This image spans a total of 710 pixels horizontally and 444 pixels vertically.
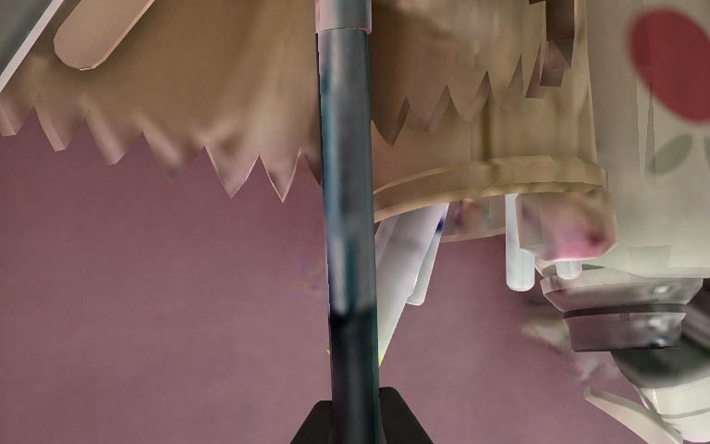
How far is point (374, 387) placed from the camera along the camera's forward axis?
4.22 inches

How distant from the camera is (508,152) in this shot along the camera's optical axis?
0.14 metres

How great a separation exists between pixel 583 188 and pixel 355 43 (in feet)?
0.26

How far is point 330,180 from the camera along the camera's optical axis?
102mm

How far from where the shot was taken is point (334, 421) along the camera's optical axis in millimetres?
108

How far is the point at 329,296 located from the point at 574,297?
0.446 feet

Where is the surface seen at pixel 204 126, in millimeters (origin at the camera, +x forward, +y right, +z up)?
(112, -30, 19)

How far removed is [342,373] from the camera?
0.345 ft

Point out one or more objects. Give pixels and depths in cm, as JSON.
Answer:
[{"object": "standing stick", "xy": [102, 32], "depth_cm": 9.6}, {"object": "marker", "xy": [353, 326], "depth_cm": 10.4}]

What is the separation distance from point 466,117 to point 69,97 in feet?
0.23

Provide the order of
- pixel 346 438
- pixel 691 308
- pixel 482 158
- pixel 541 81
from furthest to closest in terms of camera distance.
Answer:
pixel 691 308
pixel 482 158
pixel 346 438
pixel 541 81

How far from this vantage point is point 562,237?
147 mm

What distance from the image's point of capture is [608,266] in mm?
200

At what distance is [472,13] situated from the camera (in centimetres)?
10.6

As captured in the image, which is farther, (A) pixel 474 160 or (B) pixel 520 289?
(B) pixel 520 289

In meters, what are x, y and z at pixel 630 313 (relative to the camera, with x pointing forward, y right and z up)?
(0.202, 0.097, -0.032)

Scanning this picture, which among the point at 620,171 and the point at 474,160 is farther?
the point at 620,171
